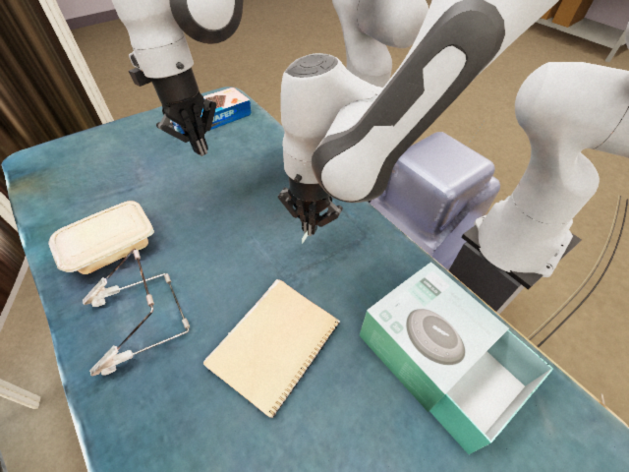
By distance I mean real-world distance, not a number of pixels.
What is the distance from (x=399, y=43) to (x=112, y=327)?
79.0 cm

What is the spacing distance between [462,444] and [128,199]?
85.8 centimetres

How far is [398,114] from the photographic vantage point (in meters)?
0.361

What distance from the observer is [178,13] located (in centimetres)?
49.8

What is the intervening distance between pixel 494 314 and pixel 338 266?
1.042 feet

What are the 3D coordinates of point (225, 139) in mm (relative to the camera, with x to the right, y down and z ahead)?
(-256, -279, 1021)

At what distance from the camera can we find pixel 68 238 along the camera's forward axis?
0.715 m

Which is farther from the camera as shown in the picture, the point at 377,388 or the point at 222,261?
the point at 222,261

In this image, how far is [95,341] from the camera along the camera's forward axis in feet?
2.105

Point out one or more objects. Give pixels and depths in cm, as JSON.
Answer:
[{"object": "tan notebook", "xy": [264, 361], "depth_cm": 61.7}, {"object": "cream lidded food container", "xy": [142, 241], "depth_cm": 74.9}, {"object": "silver wire laptop stand", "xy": [107, 359], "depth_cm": 57.1}]

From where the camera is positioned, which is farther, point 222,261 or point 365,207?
point 365,207

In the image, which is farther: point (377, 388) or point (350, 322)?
point (350, 322)

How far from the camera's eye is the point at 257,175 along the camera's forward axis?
926 mm

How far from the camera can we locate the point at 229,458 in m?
0.532

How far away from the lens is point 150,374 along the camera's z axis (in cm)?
60.7

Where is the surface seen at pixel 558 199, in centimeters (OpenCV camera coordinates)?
(41.2, -6.2, 59.7)

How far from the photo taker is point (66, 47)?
1.236 metres

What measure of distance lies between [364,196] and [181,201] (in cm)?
57.7
